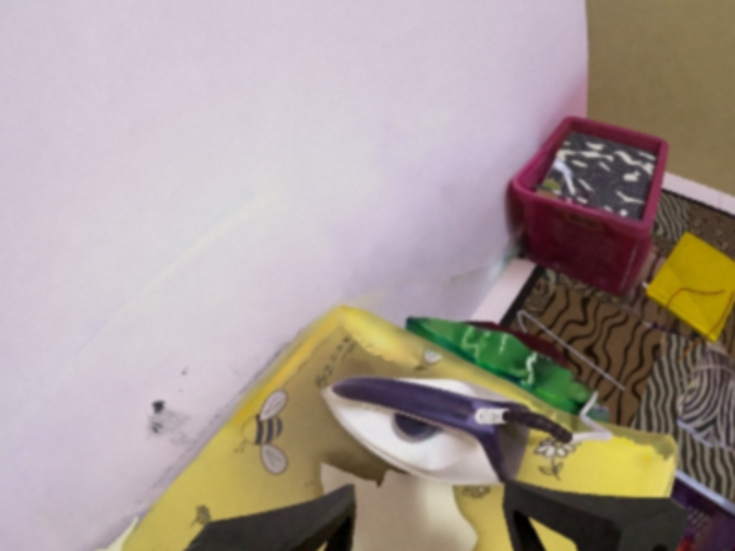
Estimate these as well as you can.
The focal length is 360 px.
- Kindly provide the distance between the point at column 663, row 546 and the maroon laundry bin located at column 556, row 230. Tell me briefly.
- About 1007 millimetres, straight-line.
- Of the laundry basket located at column 684, row 479 and the point at column 663, row 546, which sits deeper in the scene? Tell me briefly.
- That would be the laundry basket located at column 684, row 479.
- Find the real distance, not the image one, between the point at column 591, row 355 and the point at column 425, row 428. Tell me briefly.
- Just about 752 millimetres.
- How much farther from the camera is the point at column 542, row 287 than the point at column 425, row 428? Tell me briefly.
- 698 millimetres, approximately.
- Judge whether the maroon laundry bin located at column 556, row 230 lies more than 700 millimetres away from the camera. Yes or no?
- yes
- distance camera the yellow square slab located at column 711, row 270
Tell me briefly.
- Estimated at 800 millimetres.
- How far away from the viewer does the point at column 610, row 381 sit? Tell me briefly.
- Close to 769 millimetres.
- How far is the point at column 591, row 355 from me, looking through this camera? Tell me briefly.
- About 835 millimetres from the camera.
